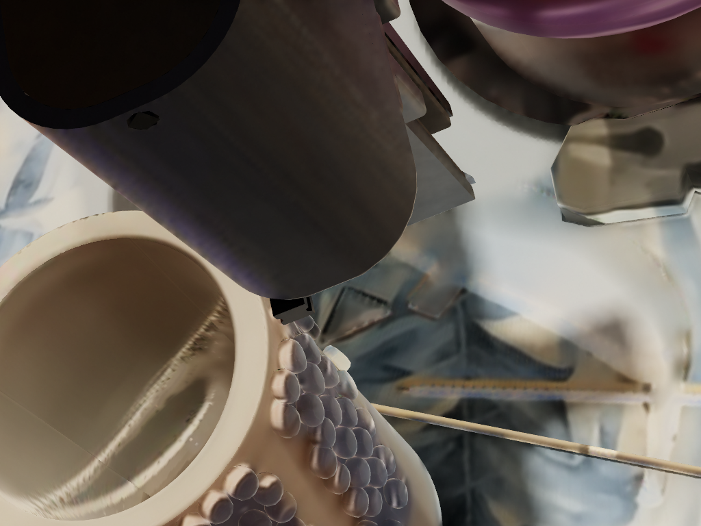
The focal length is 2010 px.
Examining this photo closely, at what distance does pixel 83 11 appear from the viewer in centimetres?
33.5

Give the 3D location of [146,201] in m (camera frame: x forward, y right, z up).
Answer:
(0.354, -0.036, 0.011)

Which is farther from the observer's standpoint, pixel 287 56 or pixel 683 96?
pixel 683 96

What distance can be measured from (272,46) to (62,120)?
0.04 meters

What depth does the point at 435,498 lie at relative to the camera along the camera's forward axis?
628 millimetres

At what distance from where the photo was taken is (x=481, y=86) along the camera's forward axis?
0.69 metres

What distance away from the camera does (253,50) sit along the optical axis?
1.079ft

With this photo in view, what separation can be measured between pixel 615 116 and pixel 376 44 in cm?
27.9

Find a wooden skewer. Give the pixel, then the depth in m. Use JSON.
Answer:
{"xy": [619, 457], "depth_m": 0.617}

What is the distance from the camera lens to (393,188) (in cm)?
38.2

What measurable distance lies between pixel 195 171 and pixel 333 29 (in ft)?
0.14

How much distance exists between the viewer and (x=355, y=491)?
0.55m

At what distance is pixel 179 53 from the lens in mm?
324

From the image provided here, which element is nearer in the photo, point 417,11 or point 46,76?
point 46,76

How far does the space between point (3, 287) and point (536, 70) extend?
0.686 feet

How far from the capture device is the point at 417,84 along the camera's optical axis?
1.618 ft

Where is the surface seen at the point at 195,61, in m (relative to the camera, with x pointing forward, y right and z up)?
(0.322, -0.025, 0.032)

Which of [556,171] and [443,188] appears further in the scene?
[556,171]
